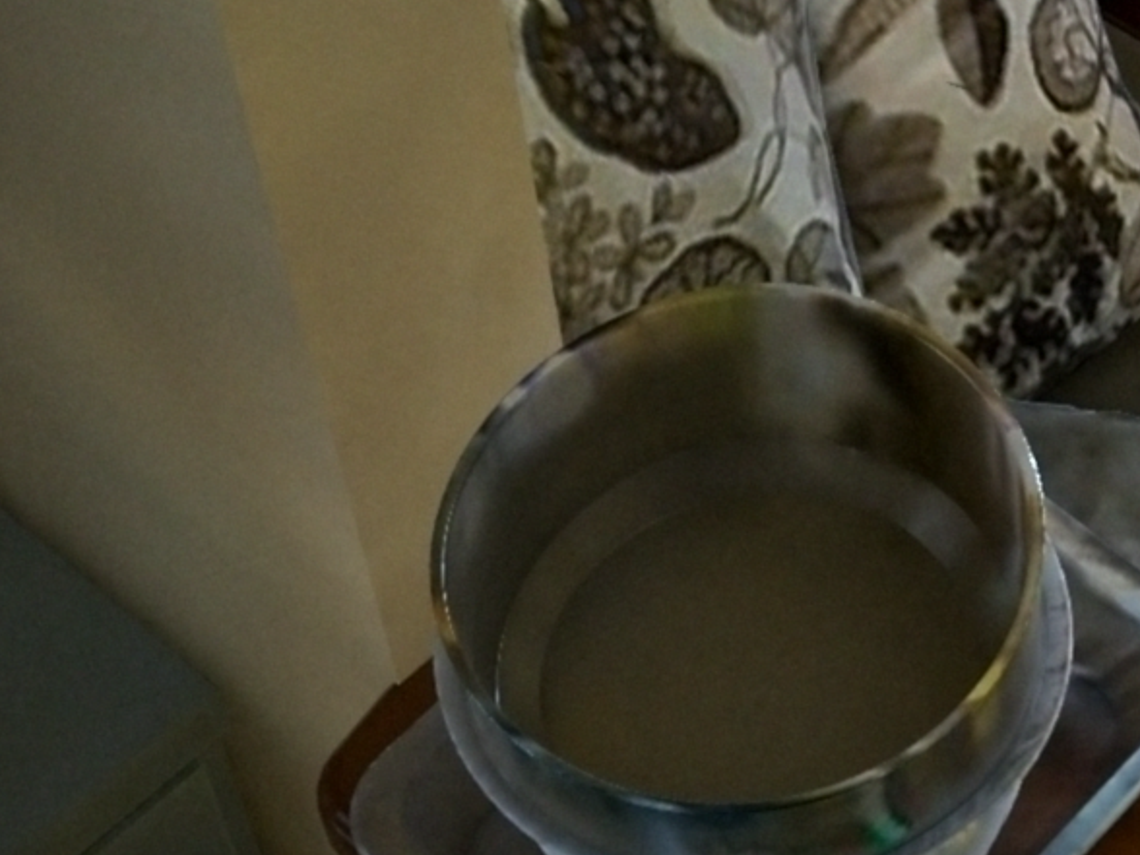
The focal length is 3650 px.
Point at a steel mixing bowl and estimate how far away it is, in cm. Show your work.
Pixel: (755, 543)
Edges: (430, 584), (1040, 584)
Size in the image = 1040 − 430 = 610 px
Actual size ≈ 24.7 cm
Distance from the camera = focal length × actual size ÷ size in the image = 3650 × 24.7 ÷ 610 = 147.8 cm
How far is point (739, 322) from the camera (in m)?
1.503
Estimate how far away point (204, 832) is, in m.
1.937
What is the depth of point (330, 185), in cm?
141.4
